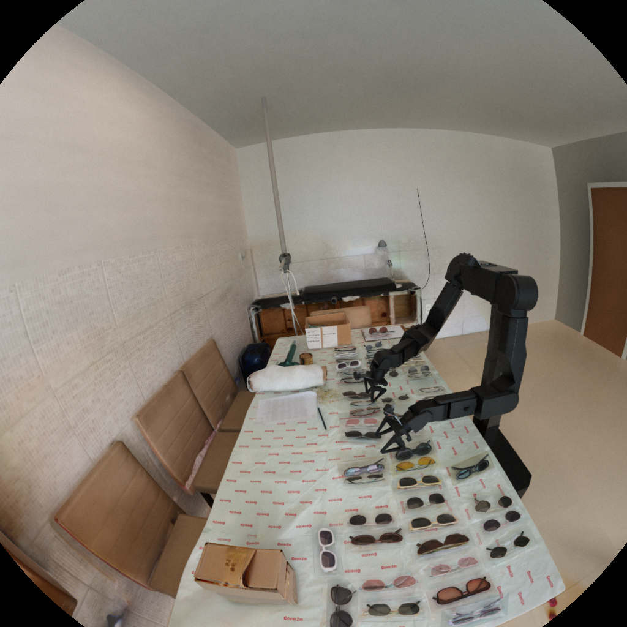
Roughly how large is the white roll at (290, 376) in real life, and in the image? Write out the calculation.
Real size ≈ 44.0 cm
Opposite edges: (246, 379), (326, 375)
Apparent size = √((326 − 246)² + (379 − 375)²) = 80 px
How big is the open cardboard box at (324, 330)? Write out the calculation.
Real size ≈ 30.2 cm
Opposite edges: (305, 333), (350, 327)
Apparent size = √((350 − 305)² + (333 − 327)²) = 45 px
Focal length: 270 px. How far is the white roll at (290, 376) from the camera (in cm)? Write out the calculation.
Distance = focal length × real size ÷ apparent size = 270 × 44.0 ÷ 80 = 148.5 cm
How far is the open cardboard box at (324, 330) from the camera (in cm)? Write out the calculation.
Distance = focal length × real size ÷ apparent size = 270 × 30.2 ÷ 45 = 181.2 cm
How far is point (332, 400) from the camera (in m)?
1.234
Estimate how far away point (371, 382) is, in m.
1.037
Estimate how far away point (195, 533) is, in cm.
79.5
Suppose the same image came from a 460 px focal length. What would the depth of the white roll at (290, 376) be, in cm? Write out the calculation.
Distance = focal length × real size ÷ apparent size = 460 × 44.0 ÷ 80 = 253.0 cm
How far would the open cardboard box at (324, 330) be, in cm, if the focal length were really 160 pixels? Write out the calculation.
Distance = focal length × real size ÷ apparent size = 160 × 30.2 ÷ 45 = 107.4 cm
